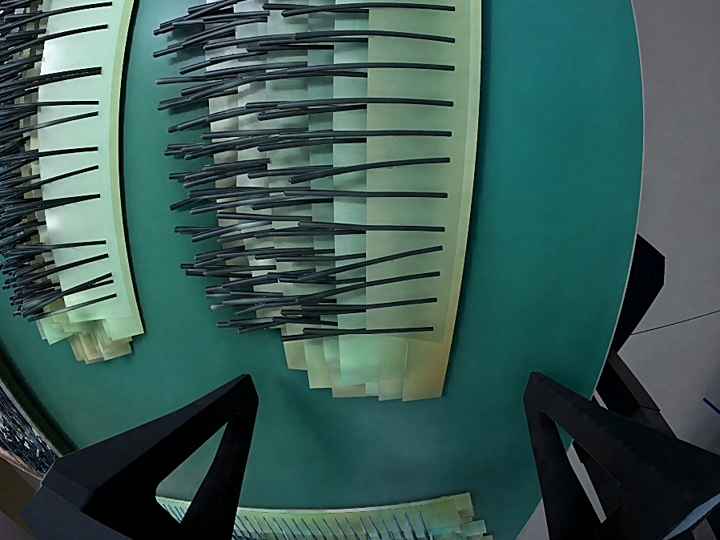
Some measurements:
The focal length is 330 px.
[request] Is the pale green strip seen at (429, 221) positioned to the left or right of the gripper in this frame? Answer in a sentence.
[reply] To grasp the pale green strip seen at (429, 221), the jaws have to slide right.
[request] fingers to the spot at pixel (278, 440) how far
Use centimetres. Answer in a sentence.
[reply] The separation between the fingertips and the spot at pixel (278, 440) measures 8.2cm.
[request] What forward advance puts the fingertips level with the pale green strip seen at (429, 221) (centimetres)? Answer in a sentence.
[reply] The approach depth from the fingertips to the pale green strip seen at (429, 221) is about 0.7cm.
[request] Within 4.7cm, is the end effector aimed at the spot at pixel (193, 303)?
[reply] No.
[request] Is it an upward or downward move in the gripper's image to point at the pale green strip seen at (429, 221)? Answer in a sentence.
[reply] To point straight at the pale green strip seen at (429, 221), the robot's hand shifts in its camera picture up.
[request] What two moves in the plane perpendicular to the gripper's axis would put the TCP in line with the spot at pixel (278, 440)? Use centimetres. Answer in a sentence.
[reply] Aligning the claw with the spot at pixel (278, 440) in the gripper's own frame takes 5.7cm to the left and 5.7cm down.
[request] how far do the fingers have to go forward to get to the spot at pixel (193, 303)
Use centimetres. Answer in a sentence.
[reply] The spot at pixel (193, 303) lies ahead of the gripper tips, along the gripper axis, by 1.5cm.
